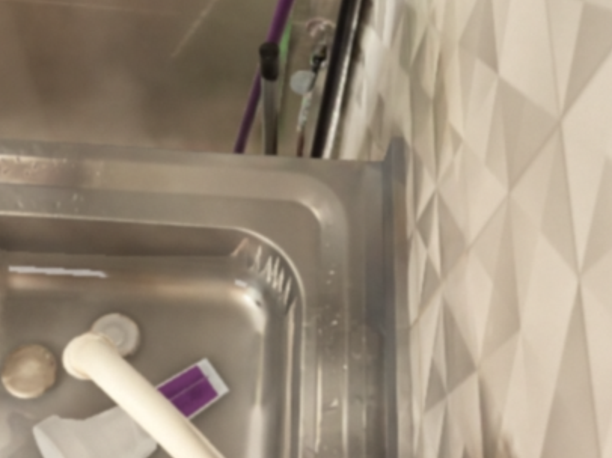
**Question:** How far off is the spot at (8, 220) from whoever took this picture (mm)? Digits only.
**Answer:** 853

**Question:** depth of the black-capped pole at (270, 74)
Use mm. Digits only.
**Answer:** 968

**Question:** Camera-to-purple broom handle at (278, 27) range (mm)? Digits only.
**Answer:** 1130

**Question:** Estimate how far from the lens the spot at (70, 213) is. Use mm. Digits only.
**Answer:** 848

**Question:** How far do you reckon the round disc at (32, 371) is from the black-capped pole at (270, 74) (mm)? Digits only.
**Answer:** 418

